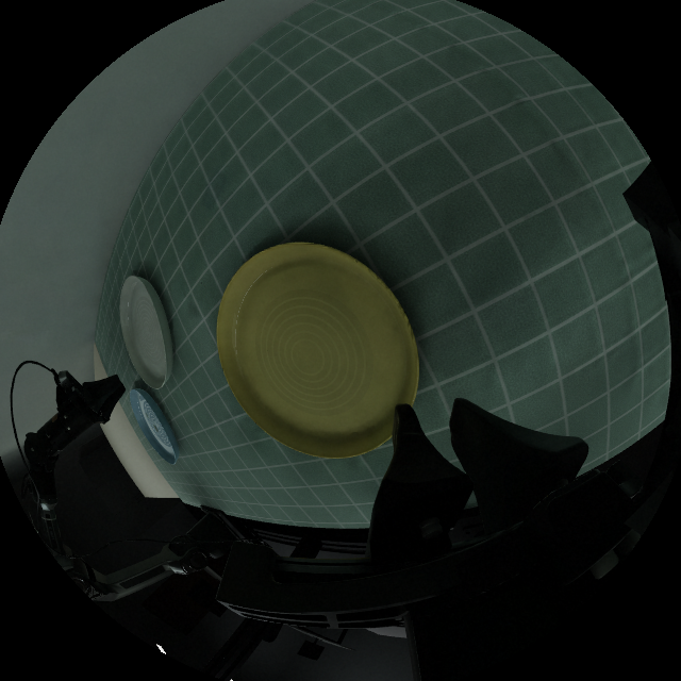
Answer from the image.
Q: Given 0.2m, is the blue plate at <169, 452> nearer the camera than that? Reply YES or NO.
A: NO
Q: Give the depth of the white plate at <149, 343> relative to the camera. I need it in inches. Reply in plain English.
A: The camera sees the white plate at <149, 343> at a depth of 12.5in.
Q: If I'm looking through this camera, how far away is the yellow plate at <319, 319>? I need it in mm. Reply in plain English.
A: The yellow plate at <319, 319> lies at roughly 190mm from the camera.
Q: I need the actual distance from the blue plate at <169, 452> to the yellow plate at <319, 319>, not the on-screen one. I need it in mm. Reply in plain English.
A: A string stretched from the blue plate at <169, 452> to the yellow plate at <319, 319> would measure 519mm.
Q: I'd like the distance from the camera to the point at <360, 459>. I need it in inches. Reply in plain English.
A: Seen from the camera, the point at <360, 459> lies at a depth of 8.7in.
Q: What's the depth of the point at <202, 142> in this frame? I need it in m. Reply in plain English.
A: Relative to the camera, the point at <202, 142> sits at a depth of 0.188m.
